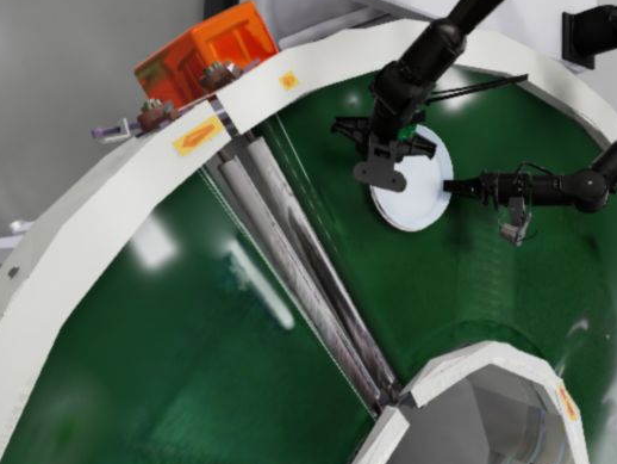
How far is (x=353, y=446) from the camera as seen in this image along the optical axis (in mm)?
1084

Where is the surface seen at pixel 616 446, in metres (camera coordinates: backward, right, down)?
(-1.484, 0.680, 0.473)

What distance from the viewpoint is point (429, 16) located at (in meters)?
1.223

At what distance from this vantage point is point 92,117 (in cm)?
166.6

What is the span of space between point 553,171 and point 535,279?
9.27 inches

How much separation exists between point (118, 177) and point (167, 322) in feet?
0.700

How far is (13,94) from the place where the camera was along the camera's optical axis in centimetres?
156.3

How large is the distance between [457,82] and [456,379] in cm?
54.6

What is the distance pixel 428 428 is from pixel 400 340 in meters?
1.249

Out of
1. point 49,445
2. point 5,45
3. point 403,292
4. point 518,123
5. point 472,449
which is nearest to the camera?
point 49,445

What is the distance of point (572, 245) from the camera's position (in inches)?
56.03

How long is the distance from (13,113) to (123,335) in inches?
36.37

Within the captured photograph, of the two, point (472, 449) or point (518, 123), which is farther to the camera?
point (472, 449)

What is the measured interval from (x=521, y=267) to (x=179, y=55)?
2.560 feet

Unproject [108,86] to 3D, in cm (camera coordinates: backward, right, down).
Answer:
(-169.2, -51.6, -37.6)

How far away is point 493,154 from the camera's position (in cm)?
129.5

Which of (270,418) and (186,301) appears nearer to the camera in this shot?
(186,301)

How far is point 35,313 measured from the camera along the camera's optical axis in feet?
2.573

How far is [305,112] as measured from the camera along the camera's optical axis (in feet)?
3.452

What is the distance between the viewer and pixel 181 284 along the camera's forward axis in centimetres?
92.7

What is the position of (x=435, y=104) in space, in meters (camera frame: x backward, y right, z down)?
(-1.212, 0.233, -0.235)

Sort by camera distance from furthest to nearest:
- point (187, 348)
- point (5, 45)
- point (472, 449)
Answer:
point (472, 449) > point (5, 45) > point (187, 348)

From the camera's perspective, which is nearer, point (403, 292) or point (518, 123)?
point (403, 292)
